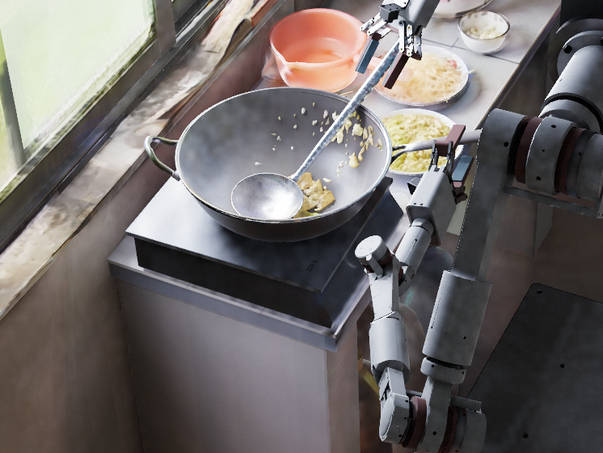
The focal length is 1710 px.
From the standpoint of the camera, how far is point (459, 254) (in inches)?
88.47

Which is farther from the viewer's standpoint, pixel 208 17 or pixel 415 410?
pixel 208 17

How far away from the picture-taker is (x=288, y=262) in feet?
9.058

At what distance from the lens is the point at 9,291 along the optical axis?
2.692 m

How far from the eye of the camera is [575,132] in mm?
2187

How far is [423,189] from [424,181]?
0.74 inches

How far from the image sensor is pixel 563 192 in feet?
7.228

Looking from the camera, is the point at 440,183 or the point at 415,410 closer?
the point at 415,410

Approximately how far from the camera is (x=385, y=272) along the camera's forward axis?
2528 mm

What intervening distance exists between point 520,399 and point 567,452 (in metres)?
0.146

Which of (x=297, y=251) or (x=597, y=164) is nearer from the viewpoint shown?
(x=597, y=164)

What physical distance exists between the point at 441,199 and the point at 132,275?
0.587 m

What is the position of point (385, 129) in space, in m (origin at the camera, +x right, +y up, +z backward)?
(0.139, 0.160, -2.836)

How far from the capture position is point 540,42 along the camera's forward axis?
3396 millimetres

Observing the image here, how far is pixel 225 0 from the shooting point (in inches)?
127.19

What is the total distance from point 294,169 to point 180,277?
27.1 centimetres

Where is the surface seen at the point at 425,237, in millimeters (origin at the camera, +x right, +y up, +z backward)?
(190, -17, -2622)

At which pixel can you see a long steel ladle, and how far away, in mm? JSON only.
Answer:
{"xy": [246, 199], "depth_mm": 2859}
